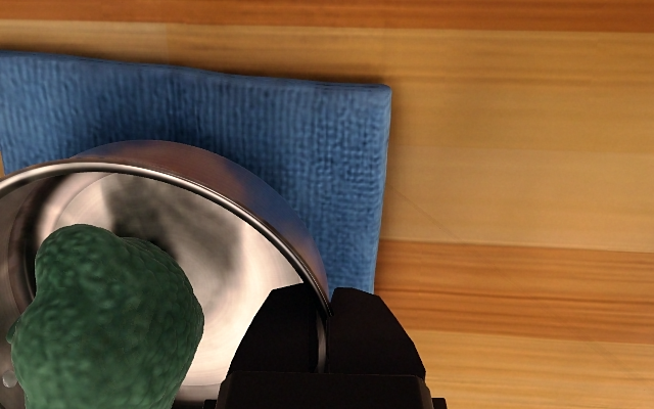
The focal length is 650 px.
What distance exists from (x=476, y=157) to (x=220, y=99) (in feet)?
0.23

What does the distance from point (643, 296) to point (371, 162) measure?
3.54 inches

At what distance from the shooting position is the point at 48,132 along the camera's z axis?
17.7 centimetres

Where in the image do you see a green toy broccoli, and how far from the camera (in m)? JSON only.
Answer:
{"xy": [84, 331], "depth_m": 0.134}

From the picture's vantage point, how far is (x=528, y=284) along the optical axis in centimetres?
19.1

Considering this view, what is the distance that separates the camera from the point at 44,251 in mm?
144

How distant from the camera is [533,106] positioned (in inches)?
6.66

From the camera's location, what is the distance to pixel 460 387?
20.9cm

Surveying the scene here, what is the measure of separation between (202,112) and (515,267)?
0.10 m

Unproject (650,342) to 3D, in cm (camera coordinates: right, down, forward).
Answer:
(9.6, 4.1, 19.5)

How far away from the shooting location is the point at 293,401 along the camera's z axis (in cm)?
8.3

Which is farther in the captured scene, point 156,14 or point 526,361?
point 526,361

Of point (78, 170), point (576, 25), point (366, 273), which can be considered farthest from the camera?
point (366, 273)

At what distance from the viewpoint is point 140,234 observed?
0.17 metres

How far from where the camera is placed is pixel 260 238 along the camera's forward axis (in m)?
0.17

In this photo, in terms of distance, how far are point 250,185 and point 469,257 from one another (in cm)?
7.3

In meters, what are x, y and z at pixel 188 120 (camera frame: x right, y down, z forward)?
(-0.036, -0.022, 0.171)

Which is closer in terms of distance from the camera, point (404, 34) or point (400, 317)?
point (404, 34)
